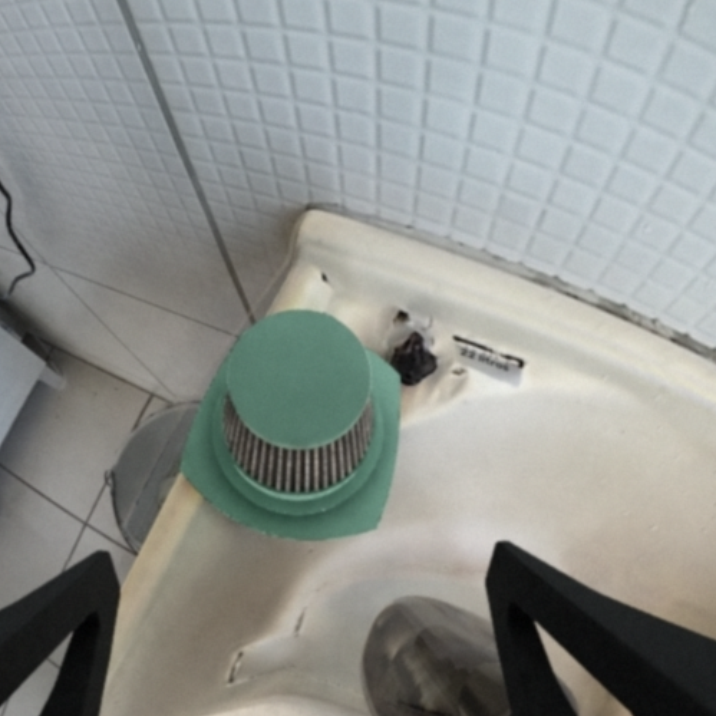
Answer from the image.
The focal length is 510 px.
How far is point <518, 653> from where the picture was taken? I need it in m. Answer: That's 0.091 m.
I'd like the distance from the camera to point <570, 535>. I need it in m. Answer: The depth is 0.395 m.
Give me the range from the camera to point <6, 347>. I need it in m. Answer: I'd estimate 0.947 m.
Is it the case that point <623, 490> lies farther from the camera than point <104, 576>? Answer: yep
